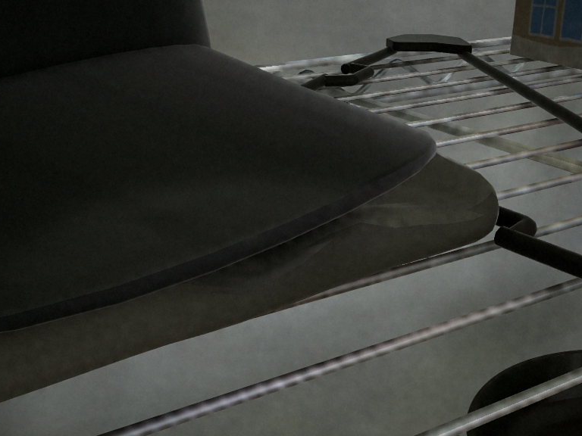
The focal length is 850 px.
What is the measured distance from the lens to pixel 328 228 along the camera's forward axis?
19.2 centimetres

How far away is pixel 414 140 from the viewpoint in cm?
16.1

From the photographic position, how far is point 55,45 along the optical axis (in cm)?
18.0

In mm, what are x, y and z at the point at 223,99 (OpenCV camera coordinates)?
(-13, -23, 169)

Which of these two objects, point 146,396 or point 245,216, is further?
point 146,396

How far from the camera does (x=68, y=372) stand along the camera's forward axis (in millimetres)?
165

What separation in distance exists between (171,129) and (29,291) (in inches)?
1.80

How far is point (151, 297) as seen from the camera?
170mm

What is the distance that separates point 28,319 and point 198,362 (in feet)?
2.28

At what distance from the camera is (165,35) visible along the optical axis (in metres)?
0.21

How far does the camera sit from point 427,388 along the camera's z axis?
90.6cm

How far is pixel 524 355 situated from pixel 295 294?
31.82 inches

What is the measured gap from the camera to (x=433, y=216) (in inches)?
8.03

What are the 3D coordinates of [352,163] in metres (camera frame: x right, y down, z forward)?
(0.010, -0.009, 0.143)

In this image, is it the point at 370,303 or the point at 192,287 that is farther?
the point at 370,303

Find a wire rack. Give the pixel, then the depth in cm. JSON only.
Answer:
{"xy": [384, 98], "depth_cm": 53.4}

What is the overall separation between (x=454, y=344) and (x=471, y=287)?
0.07 meters

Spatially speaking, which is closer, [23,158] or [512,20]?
[23,158]
